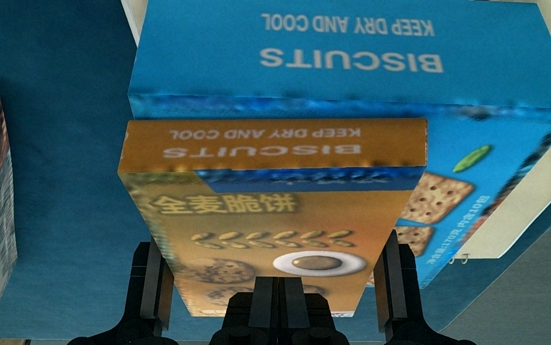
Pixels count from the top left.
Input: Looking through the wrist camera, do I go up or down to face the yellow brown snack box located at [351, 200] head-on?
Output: up
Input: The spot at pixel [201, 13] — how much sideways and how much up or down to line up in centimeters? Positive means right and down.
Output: -2.5, -9.0
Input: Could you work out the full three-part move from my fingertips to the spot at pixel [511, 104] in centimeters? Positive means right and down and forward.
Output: +7.0, -6.1, +1.3
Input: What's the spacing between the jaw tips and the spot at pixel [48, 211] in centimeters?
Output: 23.6
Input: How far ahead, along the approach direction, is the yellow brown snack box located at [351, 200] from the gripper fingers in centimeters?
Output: 1.4
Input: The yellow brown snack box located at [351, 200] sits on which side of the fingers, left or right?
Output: right
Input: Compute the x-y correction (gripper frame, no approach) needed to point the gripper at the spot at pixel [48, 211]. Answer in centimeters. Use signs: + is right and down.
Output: -14.8, +1.1
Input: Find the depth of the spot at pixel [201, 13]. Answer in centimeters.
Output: 16.8
